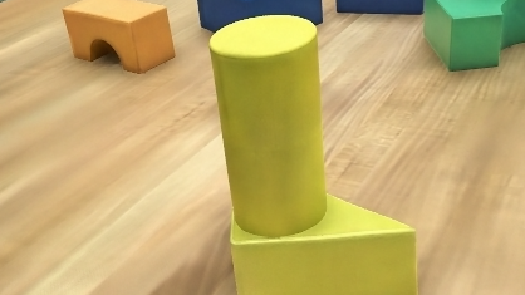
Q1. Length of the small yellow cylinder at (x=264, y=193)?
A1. ~8.2 cm

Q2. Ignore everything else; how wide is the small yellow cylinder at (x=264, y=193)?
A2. ~3.7 cm

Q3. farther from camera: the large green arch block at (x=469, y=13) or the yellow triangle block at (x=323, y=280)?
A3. the large green arch block

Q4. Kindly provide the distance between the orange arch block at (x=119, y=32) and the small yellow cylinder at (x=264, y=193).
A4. ~30.5 cm

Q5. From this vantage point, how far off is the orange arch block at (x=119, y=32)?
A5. ~50.8 cm

